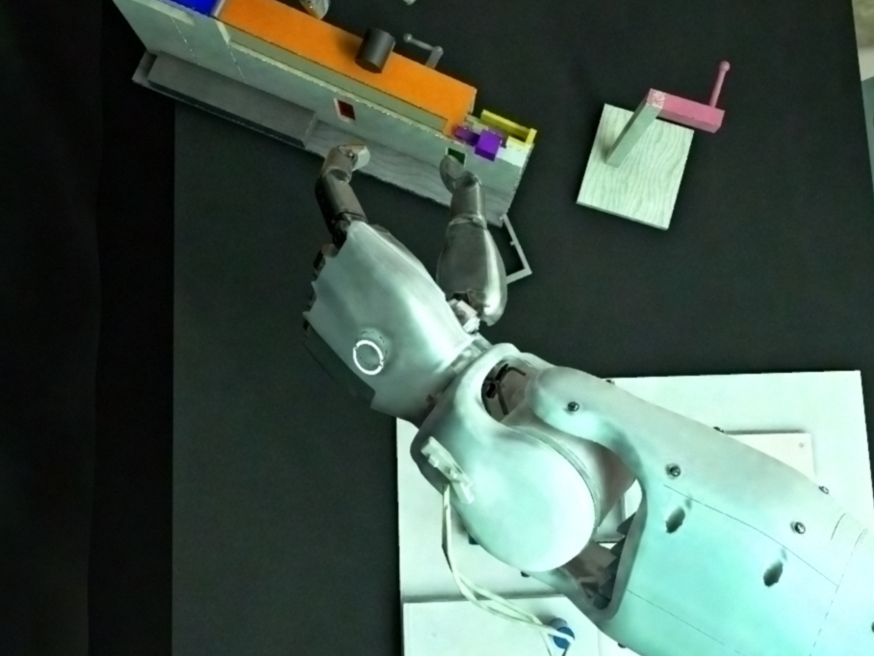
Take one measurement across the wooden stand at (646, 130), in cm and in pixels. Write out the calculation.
Real size ≈ 8.1 cm
Opposite edges: (600, 117), (690, 144)
Apparent size = √((690 - 600)² + (144 - 117)²) = 94 px
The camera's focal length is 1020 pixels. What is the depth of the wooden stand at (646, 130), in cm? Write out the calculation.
Distance = focal length · real size / apparent size = 1020 · 8.1 / 94 = 87.9 cm
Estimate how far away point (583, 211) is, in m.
0.86
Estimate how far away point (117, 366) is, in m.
1.56
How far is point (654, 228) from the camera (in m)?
0.86
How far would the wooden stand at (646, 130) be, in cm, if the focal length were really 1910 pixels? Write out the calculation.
Distance = focal length · real size / apparent size = 1910 · 8.1 / 94 = 164.6 cm
